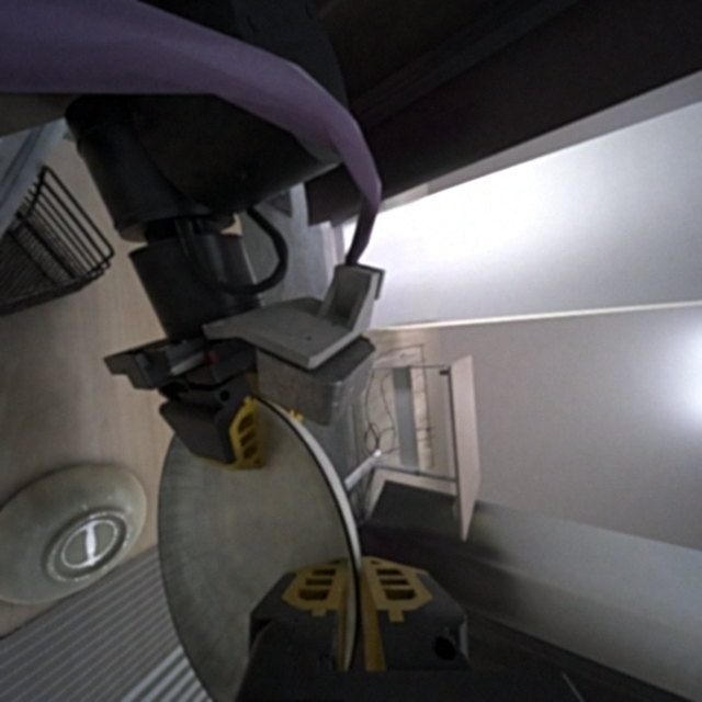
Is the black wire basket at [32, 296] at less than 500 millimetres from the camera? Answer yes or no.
Yes.
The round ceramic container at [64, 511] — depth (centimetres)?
The round ceramic container at [64, 511] sits 24.0 centimetres from the camera.
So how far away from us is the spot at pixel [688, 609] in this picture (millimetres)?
The spot at pixel [688, 609] sits 1030 millimetres from the camera.
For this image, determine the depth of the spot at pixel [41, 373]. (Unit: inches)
The distance from the camera to the spot at pixel [41, 373] is 10.5 inches.
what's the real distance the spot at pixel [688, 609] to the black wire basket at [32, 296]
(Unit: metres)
distance from the spot at pixel [688, 609] to the black wire basket at [32, 296] is roughly 2.072 metres
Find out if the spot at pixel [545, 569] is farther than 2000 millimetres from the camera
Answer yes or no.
No.
